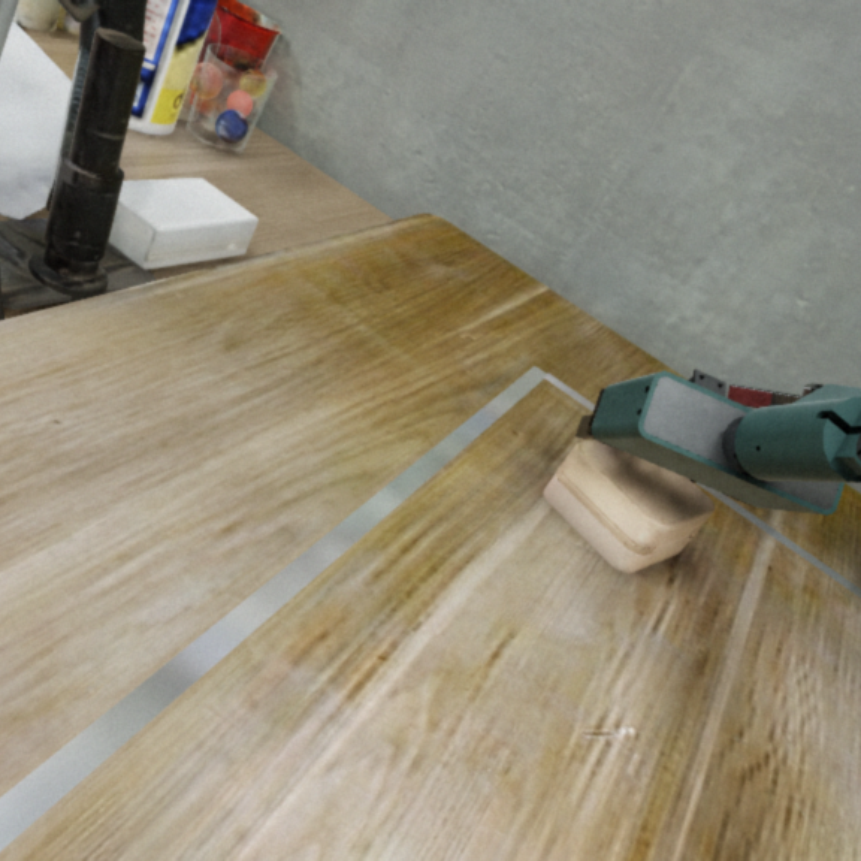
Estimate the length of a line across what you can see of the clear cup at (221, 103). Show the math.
Physical span ≈ 12.8 cm
Opposite edges: (203, 143), (245, 52)
Apparent span = √((245 − 203)² + (143 − 52)²) = 100 px
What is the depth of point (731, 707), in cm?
60.7
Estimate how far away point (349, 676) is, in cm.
48.6
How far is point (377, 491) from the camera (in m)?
0.627
